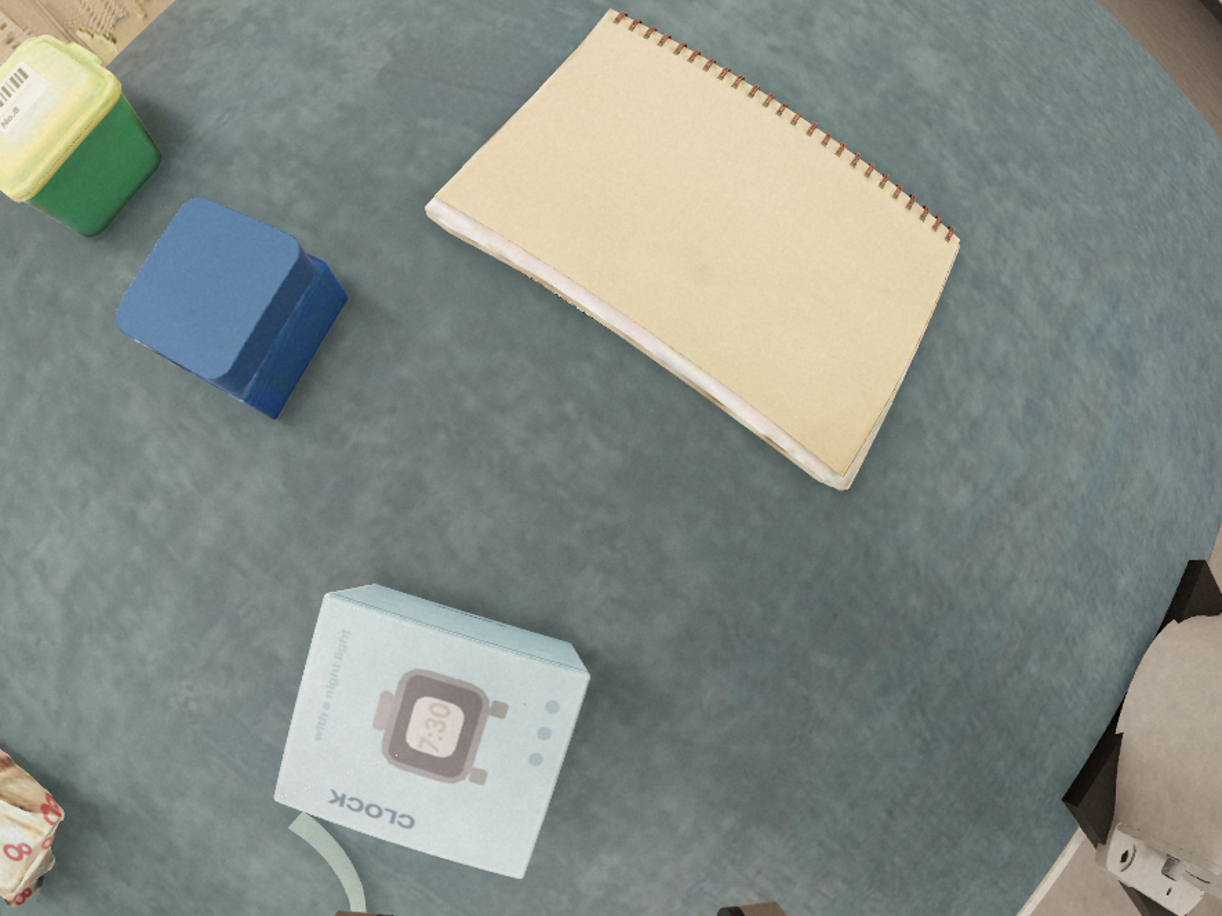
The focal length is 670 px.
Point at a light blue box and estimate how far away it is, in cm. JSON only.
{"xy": [446, 684], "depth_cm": 19.1}
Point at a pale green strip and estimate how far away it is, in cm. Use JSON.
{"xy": [305, 831], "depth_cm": 24.7}
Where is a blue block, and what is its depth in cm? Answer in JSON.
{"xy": [186, 297], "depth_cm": 21.1}
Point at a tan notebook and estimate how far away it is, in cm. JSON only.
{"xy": [770, 316], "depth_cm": 25.9}
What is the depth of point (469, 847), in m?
0.189
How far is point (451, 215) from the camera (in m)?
0.262
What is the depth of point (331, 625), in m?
0.192
